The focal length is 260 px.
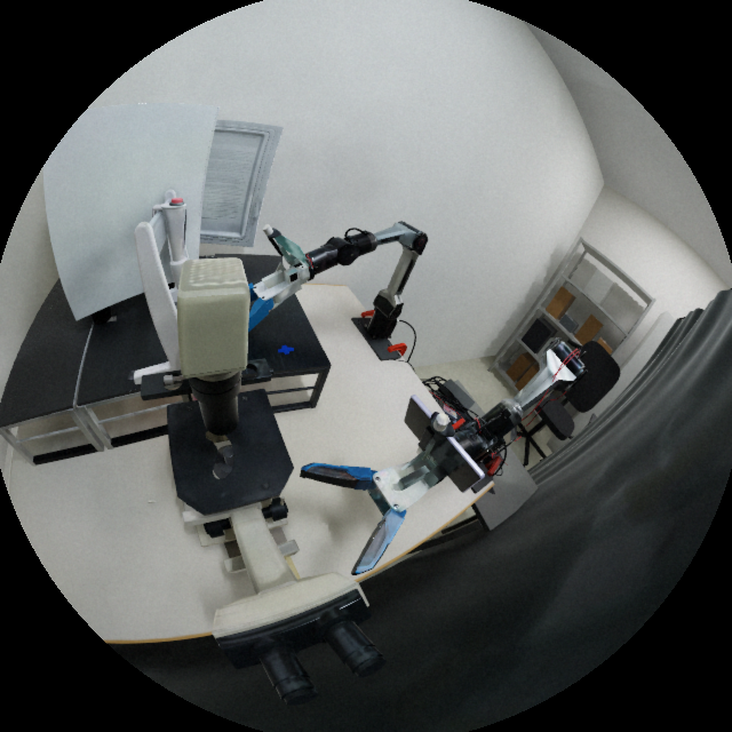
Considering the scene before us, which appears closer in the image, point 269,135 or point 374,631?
point 374,631

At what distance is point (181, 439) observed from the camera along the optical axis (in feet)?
1.017

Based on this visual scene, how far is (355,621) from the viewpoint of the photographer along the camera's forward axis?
0.134 metres

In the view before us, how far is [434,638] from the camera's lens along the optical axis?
0.202 m

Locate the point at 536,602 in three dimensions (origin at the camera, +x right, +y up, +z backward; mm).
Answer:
(191, -264, -160)

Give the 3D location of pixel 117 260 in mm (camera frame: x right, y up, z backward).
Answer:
(-529, 225, -343)

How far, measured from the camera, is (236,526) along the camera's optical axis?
26.6 centimetres

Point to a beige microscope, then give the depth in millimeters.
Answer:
[233,486], 298 millimeters

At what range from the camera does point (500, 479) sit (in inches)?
31.39

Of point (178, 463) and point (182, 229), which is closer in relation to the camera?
point (178, 463)

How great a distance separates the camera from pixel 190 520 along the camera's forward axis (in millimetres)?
263

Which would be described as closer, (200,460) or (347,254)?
(200,460)

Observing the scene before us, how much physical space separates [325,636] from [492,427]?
40.7cm

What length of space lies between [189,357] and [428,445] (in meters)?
0.308

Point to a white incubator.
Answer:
[244, 153]

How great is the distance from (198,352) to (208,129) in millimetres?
556

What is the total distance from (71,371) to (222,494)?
0.433 metres

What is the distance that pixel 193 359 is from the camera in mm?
167

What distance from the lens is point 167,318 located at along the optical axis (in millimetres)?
304
